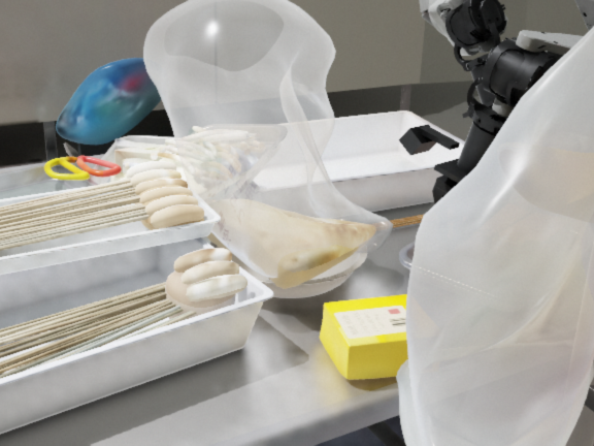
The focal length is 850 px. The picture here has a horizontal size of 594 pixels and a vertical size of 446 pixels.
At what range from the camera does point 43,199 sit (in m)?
0.998

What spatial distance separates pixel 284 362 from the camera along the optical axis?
35.26 inches

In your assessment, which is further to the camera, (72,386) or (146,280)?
(146,280)

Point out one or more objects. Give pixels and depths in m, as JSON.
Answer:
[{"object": "yellow tissue pack", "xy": [361, 330], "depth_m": 0.868}, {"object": "scissors", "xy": [66, 163], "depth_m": 1.305}, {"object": "large translucent bag", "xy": [585, 142], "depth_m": 0.652}]

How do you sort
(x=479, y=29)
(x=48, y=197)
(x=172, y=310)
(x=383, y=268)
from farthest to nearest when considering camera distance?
(x=479, y=29) → (x=383, y=268) → (x=48, y=197) → (x=172, y=310)

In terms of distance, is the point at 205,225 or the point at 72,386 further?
the point at 205,225

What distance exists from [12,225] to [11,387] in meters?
0.243

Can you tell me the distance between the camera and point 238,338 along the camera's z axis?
901 millimetres

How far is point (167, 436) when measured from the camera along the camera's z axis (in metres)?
0.783

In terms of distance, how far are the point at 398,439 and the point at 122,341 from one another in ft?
1.792

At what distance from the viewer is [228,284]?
33.85 inches

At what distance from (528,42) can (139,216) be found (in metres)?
0.474

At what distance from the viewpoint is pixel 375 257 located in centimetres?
112.6

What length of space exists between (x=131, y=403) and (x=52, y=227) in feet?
0.759

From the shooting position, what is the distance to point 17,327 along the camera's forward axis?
2.854ft

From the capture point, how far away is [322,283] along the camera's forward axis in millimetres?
994

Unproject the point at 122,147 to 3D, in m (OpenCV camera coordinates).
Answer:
(-0.292, -0.127, 1.429)

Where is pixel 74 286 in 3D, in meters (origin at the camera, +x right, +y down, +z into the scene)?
(-0.263, 0.075, 1.013)
